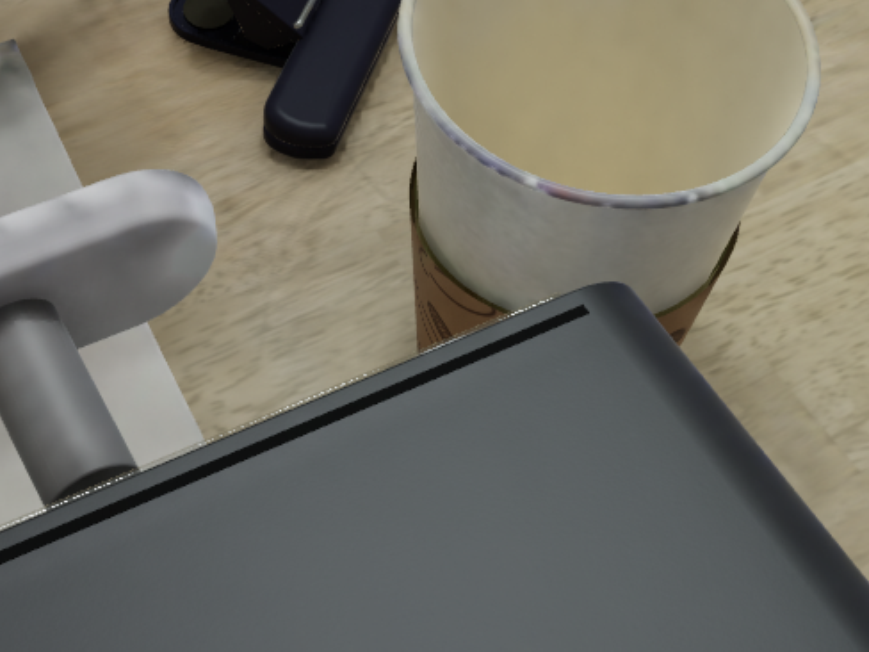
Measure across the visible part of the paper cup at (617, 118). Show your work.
Real size ≈ 8.0 cm
Opposite edges: (415, 122), (811, 116)
Apparent size = √((811 - 415)² + (122 - 116)²) = 396 px
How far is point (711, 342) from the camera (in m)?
0.508
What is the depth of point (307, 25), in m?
0.554
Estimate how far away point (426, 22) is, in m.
0.430
